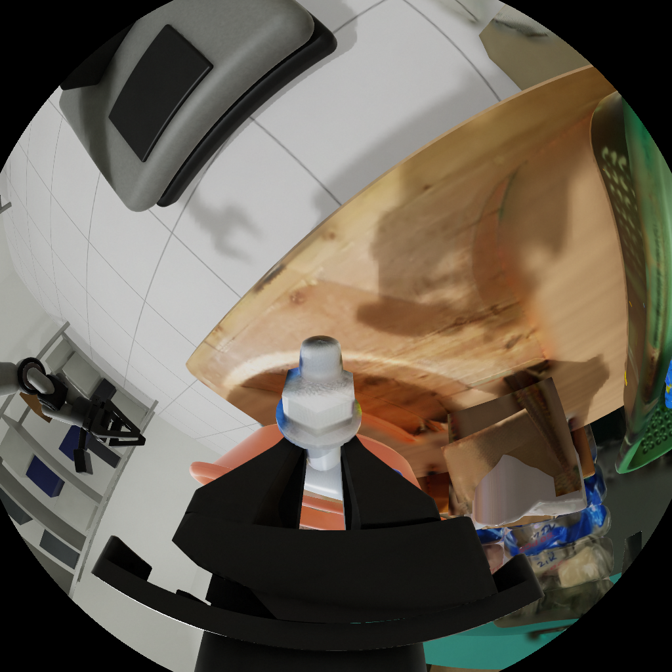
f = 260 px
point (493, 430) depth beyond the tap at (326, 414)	7.9cm.
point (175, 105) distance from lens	20.5cm.
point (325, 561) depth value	3.8cm.
